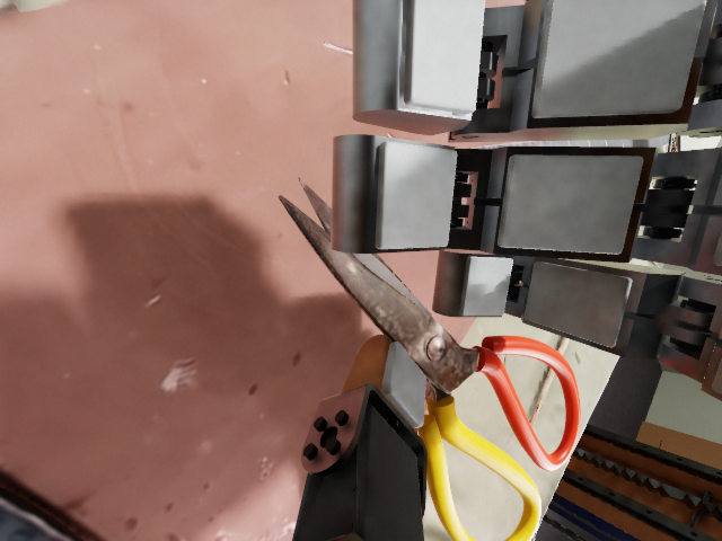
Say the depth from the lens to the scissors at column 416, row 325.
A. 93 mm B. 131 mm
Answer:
B
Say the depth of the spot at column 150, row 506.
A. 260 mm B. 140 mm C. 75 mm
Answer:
B
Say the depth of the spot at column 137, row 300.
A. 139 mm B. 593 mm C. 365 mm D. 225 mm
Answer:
A
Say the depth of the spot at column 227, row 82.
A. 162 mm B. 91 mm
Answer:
A
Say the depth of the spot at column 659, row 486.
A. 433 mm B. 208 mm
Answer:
A
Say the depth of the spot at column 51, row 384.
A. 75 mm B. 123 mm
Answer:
B
